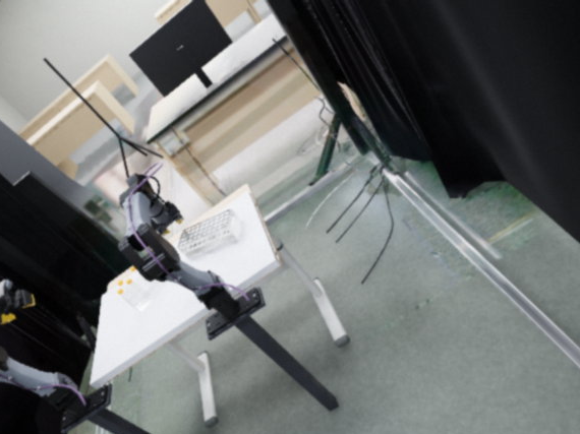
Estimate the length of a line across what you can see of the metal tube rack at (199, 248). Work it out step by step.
Actual size ≈ 27.3 cm
Edge pixels: (177, 248), (242, 220)
Apparent size = √((242 - 177)² + (248 - 220)²) = 71 px
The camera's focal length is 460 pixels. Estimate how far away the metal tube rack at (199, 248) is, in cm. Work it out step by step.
Distance from the camera = focal length × actual size / apparent size = 460 × 27.3 / 71 = 176.9 cm
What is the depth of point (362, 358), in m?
1.841
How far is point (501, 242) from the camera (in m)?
1.816
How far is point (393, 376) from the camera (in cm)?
171.1
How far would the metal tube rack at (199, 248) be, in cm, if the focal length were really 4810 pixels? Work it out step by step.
Distance from the camera = focal length × actual size / apparent size = 4810 × 27.3 / 71 = 1849.5 cm
